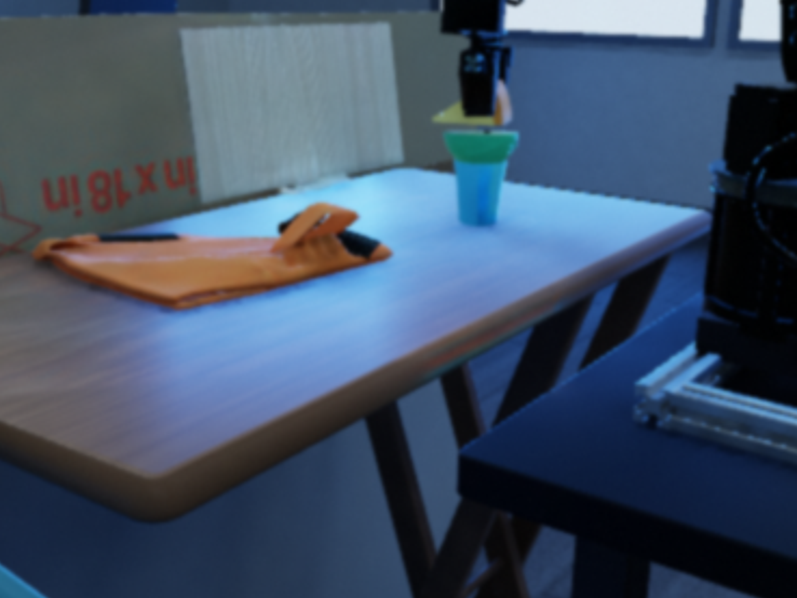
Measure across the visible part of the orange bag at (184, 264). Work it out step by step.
Actual size ≈ 20.0 cm
Edge pixels: (80, 279), (374, 239)
Size in pixels = √((374 - 80)² + (279 - 239)²) = 297 px
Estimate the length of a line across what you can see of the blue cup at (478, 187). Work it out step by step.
Actual size ≈ 5.1 cm
Edge pixels: (477, 226), (480, 164)
Size in pixels = √((480 - 477)² + (226 - 164)²) = 62 px
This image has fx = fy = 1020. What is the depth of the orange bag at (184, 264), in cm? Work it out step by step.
Depth = focal length · actual size / size in pixels = 1020 · 20.0 / 297 = 68.7 cm
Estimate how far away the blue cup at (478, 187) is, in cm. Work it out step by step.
Depth = focal length · actual size / size in pixels = 1020 · 5.1 / 62 = 83.9 cm
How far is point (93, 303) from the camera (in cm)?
61.8
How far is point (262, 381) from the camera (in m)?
0.501
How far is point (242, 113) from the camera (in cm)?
91.2
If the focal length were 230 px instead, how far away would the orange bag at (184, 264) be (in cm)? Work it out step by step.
Depth = focal length · actual size / size in pixels = 230 · 20.0 / 297 = 15.5 cm
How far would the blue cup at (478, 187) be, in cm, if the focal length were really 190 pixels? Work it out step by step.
Depth = focal length · actual size / size in pixels = 190 · 5.1 / 62 = 15.6 cm
